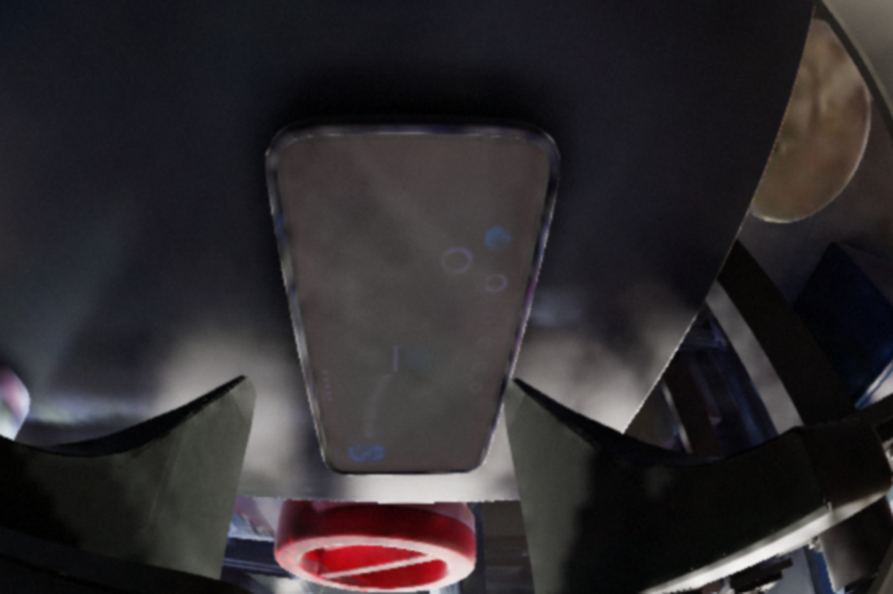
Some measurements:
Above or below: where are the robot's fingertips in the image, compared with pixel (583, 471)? above
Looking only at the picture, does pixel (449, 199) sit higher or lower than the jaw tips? higher
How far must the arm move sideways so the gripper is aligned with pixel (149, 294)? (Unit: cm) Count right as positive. -8.4
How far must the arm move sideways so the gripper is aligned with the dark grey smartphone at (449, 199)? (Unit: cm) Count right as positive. 2.0
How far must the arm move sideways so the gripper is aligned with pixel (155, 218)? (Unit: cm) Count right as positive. -7.1
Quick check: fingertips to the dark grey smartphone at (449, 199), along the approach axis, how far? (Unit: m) 0.020
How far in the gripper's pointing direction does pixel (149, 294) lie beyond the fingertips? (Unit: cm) 2.4
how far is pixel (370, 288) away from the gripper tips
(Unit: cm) 2.7
